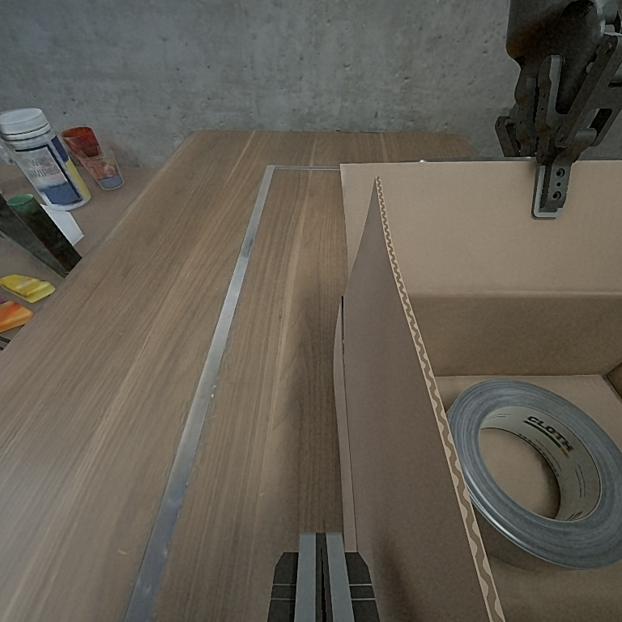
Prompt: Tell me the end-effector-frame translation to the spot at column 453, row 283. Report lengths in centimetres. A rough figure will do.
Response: right by 11 cm / up by 9 cm / forward by 17 cm

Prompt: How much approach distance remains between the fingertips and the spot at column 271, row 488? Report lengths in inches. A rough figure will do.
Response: 7 in

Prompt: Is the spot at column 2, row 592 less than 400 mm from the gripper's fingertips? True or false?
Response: true

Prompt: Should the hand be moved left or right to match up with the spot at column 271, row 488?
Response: left

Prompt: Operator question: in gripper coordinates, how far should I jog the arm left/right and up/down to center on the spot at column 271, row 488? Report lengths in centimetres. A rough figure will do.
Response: left by 4 cm / down by 10 cm

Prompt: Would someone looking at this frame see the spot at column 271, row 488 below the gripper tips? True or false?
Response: false

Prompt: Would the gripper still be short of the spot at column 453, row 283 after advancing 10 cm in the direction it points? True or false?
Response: true

